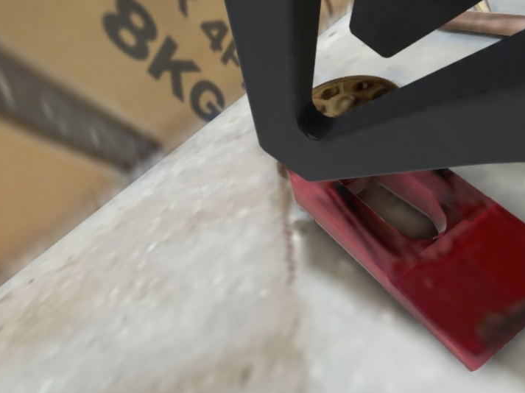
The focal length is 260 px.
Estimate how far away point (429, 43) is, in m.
0.134
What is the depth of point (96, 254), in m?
0.110
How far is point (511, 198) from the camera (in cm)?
7.7
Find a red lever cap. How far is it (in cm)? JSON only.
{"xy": [478, 277], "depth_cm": 6.3}
